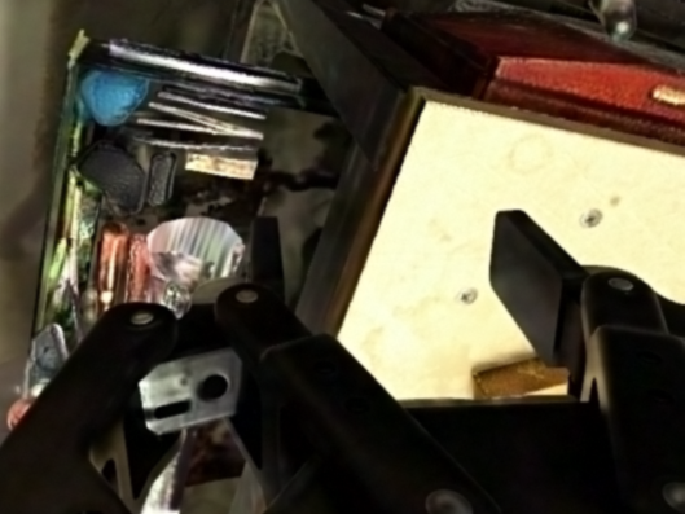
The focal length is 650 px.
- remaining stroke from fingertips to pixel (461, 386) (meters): 0.088
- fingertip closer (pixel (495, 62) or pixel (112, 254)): pixel (495, 62)
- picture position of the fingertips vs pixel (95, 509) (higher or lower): higher
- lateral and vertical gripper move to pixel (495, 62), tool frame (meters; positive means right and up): [0.065, 0.029]
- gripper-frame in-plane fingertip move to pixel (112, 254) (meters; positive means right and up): [-0.131, -0.121]
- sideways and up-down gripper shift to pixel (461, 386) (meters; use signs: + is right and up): [0.058, -0.113]
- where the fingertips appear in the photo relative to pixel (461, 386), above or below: above
